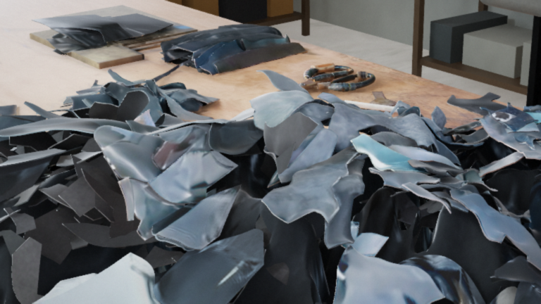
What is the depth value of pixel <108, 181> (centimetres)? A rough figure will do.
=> Its depth is about 99 cm.
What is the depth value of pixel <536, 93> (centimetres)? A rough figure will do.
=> Its depth is about 174 cm.
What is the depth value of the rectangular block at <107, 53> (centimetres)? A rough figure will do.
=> Its depth is about 179 cm.
